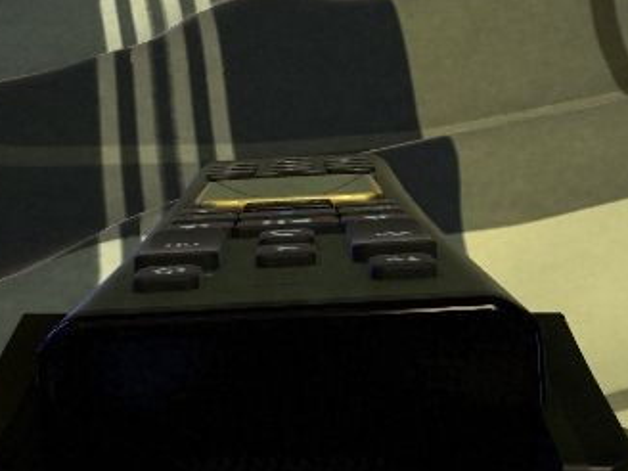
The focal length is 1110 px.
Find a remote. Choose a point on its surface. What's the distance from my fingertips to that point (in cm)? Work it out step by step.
Where the fingertips would meet: at (293, 377), depth: about 14.0 cm
Remote: at (307, 303), depth: about 11.2 cm
Ahead = object depth - fingertip depth = 11.2 - 14.0 = -2.8 cm
Right of the fingertips: about 0.2 cm
Down from the fingertips: about -1.1 cm
Straight-line distance = sqrt(ahead^2 + right^2 + down^2) = sqrt((-2.8)^2 + 0.2^2 + (-1.1)^2) = 3.0 cm
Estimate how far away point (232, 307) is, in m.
0.112
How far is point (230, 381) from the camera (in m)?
0.109
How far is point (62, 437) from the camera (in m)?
0.109
